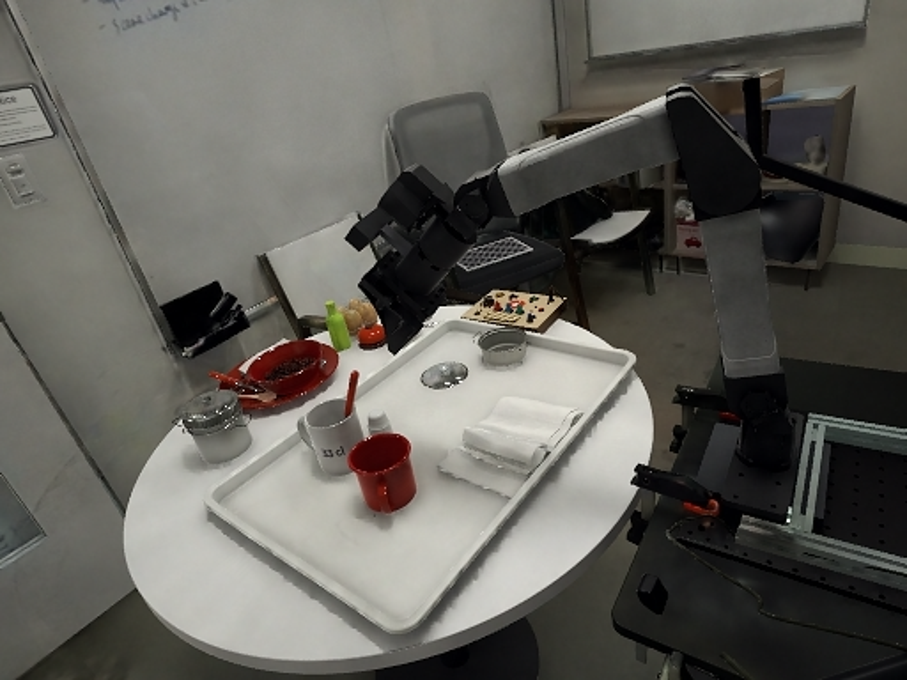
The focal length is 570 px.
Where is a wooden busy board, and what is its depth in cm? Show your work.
Pixel: (534, 305)
Opposite edges: (476, 303), (559, 317)
Apparent size = sqrt((559 - 476)**2 + (317 - 303)**2) = 84 px
Physical size ~ 19.8 cm
Depth = focal length * physical size / apparent size = 570 * 19.8 / 84 = 134.4 cm
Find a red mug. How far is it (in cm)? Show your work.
Pixel: (392, 463)
Opposite edges: (371, 435), (403, 508)
Apparent size = sqrt((403 - 371)**2 + (508 - 435)**2) = 80 px
Physical size ~ 11.6 cm
Depth = focal length * physical size / apparent size = 570 * 11.6 / 80 = 82.7 cm
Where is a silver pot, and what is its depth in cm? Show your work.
Pixel: (514, 344)
Opposite edges: (482, 350), (527, 341)
Apparent size = sqrt((527 - 482)**2 + (350 - 341)**2) = 46 px
Physical size ~ 9.5 cm
Depth = focal length * physical size / apparent size = 570 * 9.5 / 46 = 117.7 cm
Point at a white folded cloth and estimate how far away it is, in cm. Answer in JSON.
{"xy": [509, 429], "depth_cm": 90.1}
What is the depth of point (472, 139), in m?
2.411
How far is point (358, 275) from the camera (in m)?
2.212
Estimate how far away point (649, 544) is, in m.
0.694
